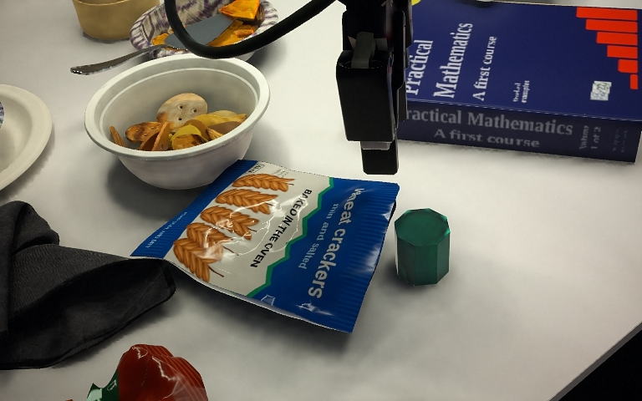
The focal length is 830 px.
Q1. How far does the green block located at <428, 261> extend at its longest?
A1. 2.1 in

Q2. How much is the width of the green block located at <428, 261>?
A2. 1.5 in

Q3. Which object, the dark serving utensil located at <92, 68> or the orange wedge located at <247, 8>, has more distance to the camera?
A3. The orange wedge

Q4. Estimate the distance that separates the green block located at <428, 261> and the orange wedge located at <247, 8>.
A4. 16.1 in

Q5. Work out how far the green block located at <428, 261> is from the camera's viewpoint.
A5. 22.9 in

